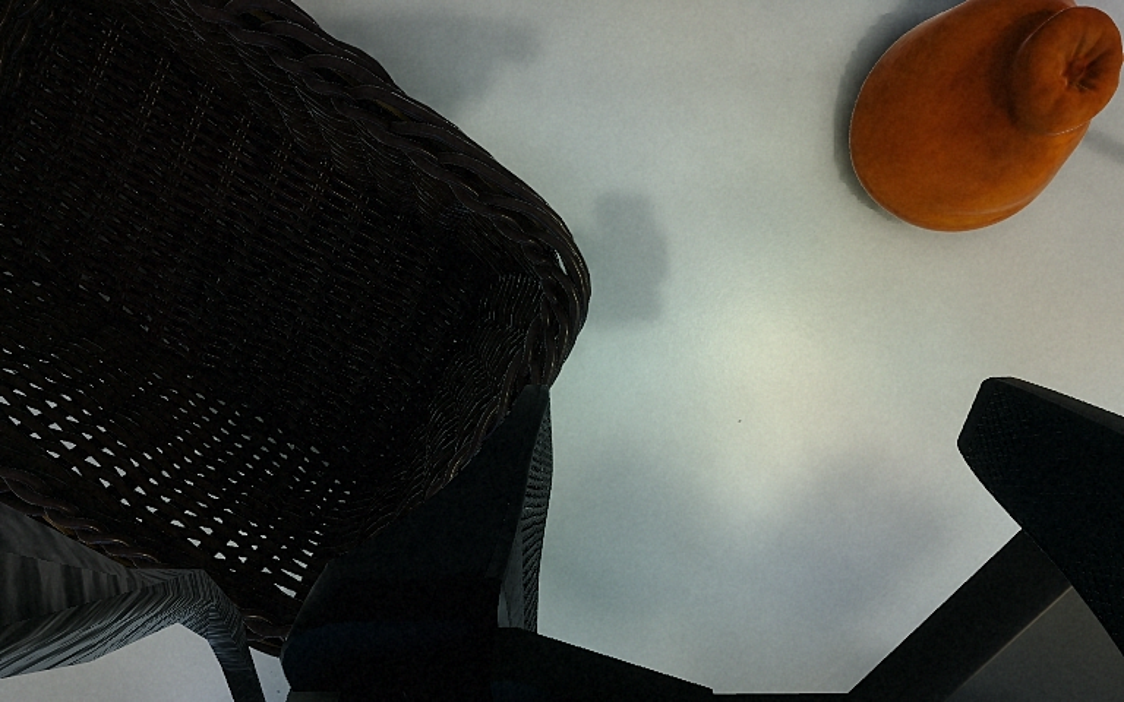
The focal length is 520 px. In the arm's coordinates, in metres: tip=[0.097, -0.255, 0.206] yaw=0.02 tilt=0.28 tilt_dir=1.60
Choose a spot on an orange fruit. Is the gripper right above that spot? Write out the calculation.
Orange fruit: pixel (976, 142)
Where the gripper would land: (661, 317)
Offset right in the picture: about 0.110 m
Offset up in the picture: about 0.073 m
Picture right, in the arm's axes = (cos(yaw), sin(yaw)) = (cos(0.02), sin(0.02)) = (1.000, 0.020)
Picture up, in the arm's axes = (-sin(yaw), cos(yaw)) = (-0.020, 1.000)
Move = offset right * picture right + offset up * picture up = 0.110 * (1.000, 0.020) + 0.073 * (-0.020, 1.000) = (0.109, 0.075) m
New position = tip + move = (0.097, -0.255) + (0.109, 0.075) = (0.206, -0.180) m
Length of the move = sqrt(0.109^2 + 0.075^2) = 0.132 m
Lined up (within 0.02 m)? 0.132 >= 0.02, so no
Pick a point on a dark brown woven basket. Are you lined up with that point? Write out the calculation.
Dark brown woven basket: pixel (420, 190)
Where the gripper would land: (661, 317)
Offset right in the picture: about -0.100 m
Offset up in the picture: about 0.059 m
Picture right, in the arm's axes = (cos(yaw), sin(yaw)) = (cos(0.02), sin(0.02)) = (1.000, 0.020)
Picture up, in the arm's axes = (-sin(yaw), cos(yaw)) = (-0.020, 1.000)
Move = offset right * picture right + offset up * picture up = -0.100 * (1.000, 0.020) + 0.059 * (-0.020, 1.000) = (-0.101, 0.057) m
New position = tip + move = (0.097, -0.255) + (-0.101, 0.057) = (-0.004, -0.198) m
Length of the move = sqrt((-0.101)^2 + 0.057^2) = 0.116 m
Lined up (within 0.02 m)? 0.116 >= 0.02, so no
